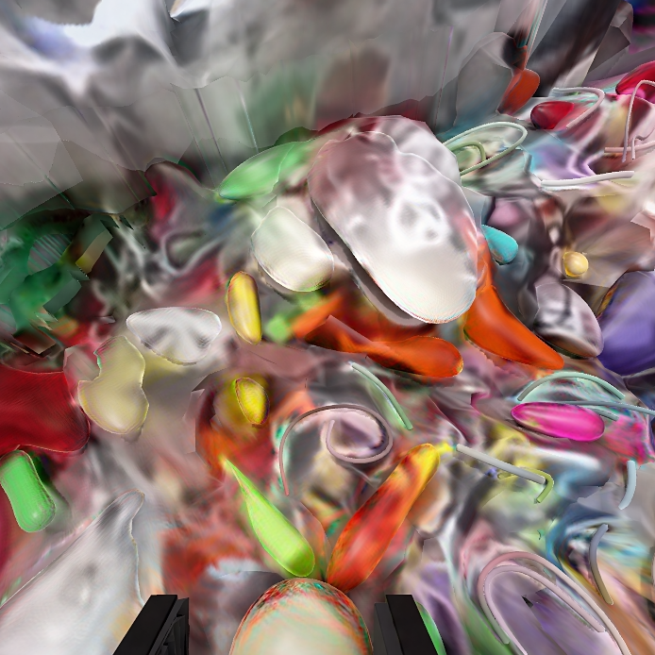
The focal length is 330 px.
- Euclidean the white packet located at column 106, row 598–the spot at column 299, row 514 (mm): 95
- the green crumpled packaging located at column 63, row 276 to the lime green teardrop trinket located at column 293, row 545 dist (mm): 212
- distance camera to the green crumpled packaging located at column 63, row 276 (mm): 203
- shallower of the white packet located at column 106, row 598 and the lime green teardrop trinket located at column 293, row 545: lime green teardrop trinket
- camera proximity the spot at column 618, row 58 vs the large red toy located at column 15, row 411: large red toy located at column 15, row 411
